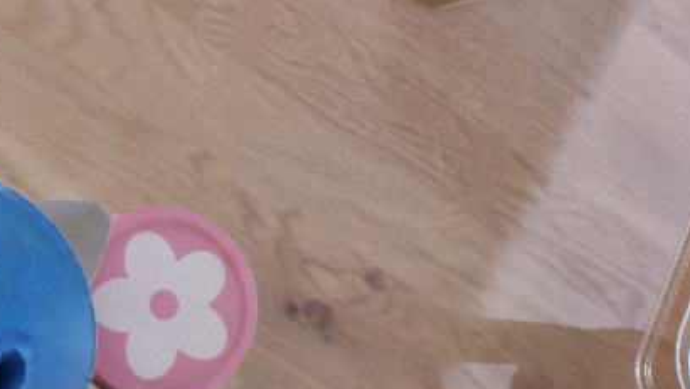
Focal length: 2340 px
[request] So how far away from us is the surface at 350,317 in this picture? Use metres.
[reply] 1.22 meters.
[request] How far away does the surface at 502,59 sit from the point where this was shot? Use metres.
[reply] 1.28 meters.
[request] Please tell me the depth of the surface at 628,226 as seen from the camera. Use metres.
[reply] 1.30 meters.
[request] The surface at 340,91 is how far from the camera? Use metres.
[reply] 1.24 meters.
[request] depth of the surface at 325,290
Use metres.
[reply] 1.22 meters.
[request] Could you estimate how far the surface at 445,169 is from the camera? Use metres.
[reply] 1.26 meters.
